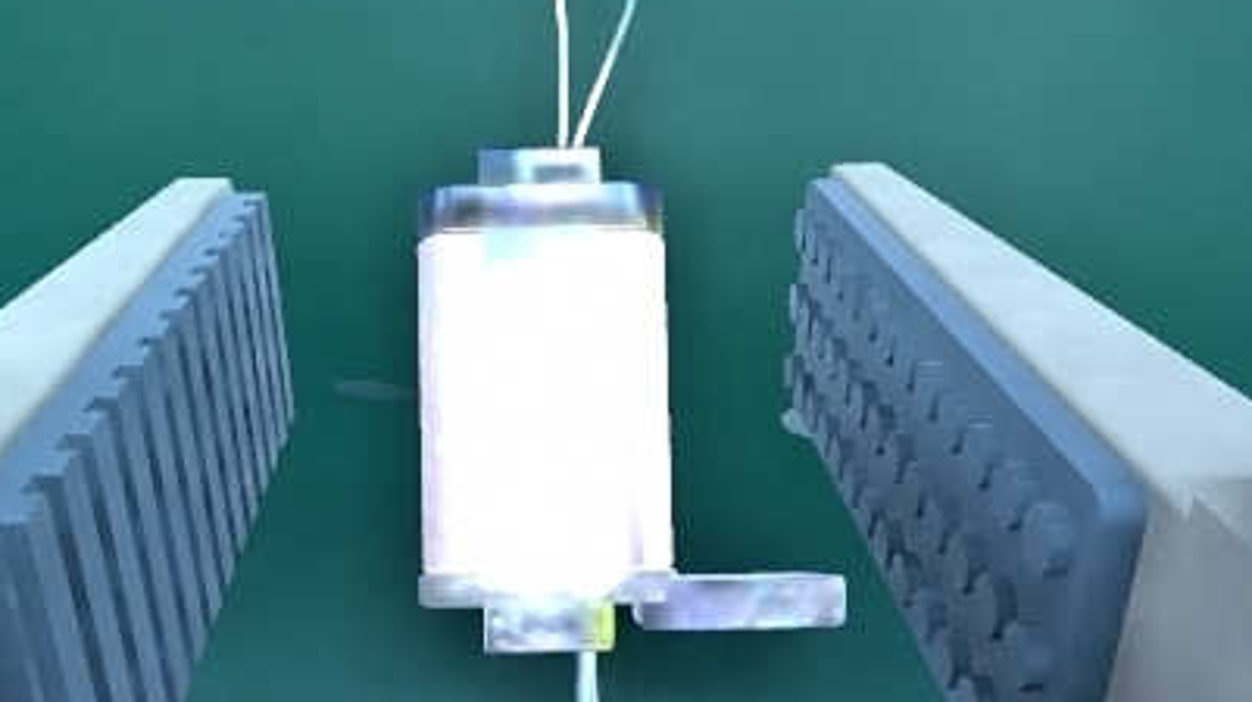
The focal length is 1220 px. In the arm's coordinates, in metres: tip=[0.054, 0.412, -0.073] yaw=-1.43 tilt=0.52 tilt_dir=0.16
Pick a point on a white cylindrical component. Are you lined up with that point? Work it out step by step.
White cylindrical component: pixel (569, 338)
Spot straight below the gripper: (537, 330)
Offset right in the image: about 0.004 m
Offset up in the image: about -0.002 m
Image right, in the arm's axes = (cos(yaw), sin(yaw)) = (cos(-1.43), sin(-1.43)) = (0.140, -0.990)
Image up, in the arm's axes = (-sin(yaw), cos(yaw)) = (0.990, 0.140)
Move = offset right * image right + offset up * image up = 0.004 * (0.140, -0.990) + (-0.002) * (0.990, 0.140) = (-0.001, -0.004) m
Target = tip + move = (0.054, 0.412) + (-0.001, -0.004) = (0.053, 0.408) m
Distance to move = sqrt((-0.001)^2 + (-0.004)^2) = 0.004 m
Lined up (within 0.02 m)? 0.004 < 0.02, so yes
